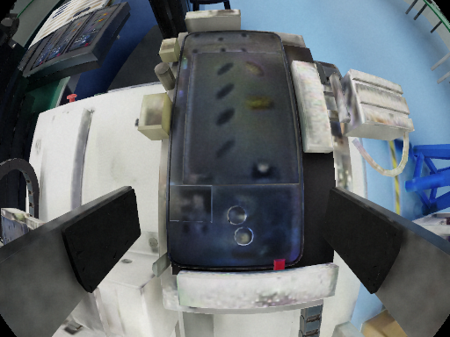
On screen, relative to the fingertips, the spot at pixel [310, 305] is lower.
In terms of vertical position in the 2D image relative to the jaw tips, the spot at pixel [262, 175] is further up.
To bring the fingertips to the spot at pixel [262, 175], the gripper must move 0.016 m to the right, 0.014 m up and 0.022 m forward.
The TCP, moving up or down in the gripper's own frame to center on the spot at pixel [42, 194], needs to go 0.035 m down.
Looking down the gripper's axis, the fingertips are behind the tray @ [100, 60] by 0.235 m.
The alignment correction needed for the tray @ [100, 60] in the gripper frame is 0.272 m to the left and 0.210 m up.
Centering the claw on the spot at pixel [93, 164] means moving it 0.180 m to the left and 0.005 m up.
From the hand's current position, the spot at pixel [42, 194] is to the left.
